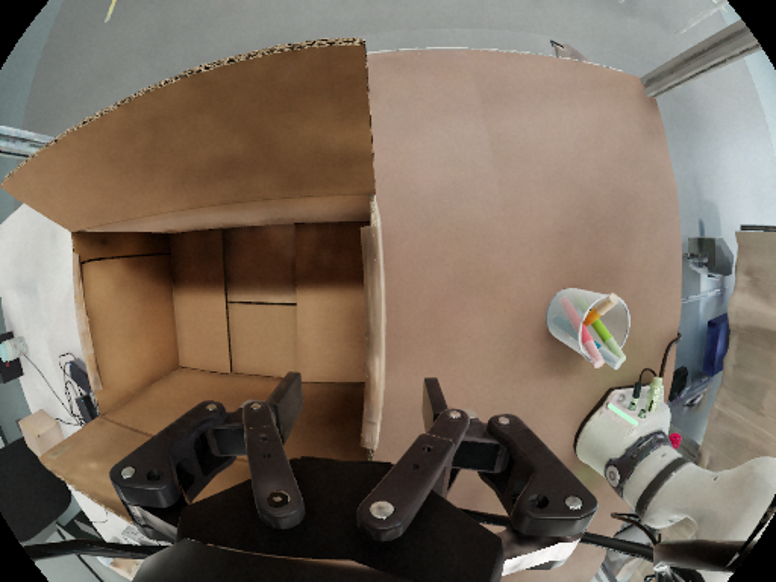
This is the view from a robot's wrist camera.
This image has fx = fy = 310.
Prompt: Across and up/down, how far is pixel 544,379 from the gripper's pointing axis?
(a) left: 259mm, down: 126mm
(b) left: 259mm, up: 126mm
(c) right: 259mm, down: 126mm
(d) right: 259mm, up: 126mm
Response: c

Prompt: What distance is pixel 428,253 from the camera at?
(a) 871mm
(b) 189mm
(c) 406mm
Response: c

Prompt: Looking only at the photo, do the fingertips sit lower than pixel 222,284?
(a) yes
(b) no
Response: a

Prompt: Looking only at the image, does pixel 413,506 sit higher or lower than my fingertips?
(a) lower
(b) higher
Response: a

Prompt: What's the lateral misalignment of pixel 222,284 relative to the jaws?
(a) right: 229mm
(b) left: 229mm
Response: b

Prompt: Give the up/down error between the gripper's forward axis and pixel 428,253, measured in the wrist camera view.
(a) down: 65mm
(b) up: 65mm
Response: b

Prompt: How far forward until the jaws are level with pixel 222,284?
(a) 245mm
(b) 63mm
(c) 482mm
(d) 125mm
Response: a

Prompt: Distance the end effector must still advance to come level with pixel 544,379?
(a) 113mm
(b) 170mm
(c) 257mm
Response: c

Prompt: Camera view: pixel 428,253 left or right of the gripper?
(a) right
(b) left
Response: a

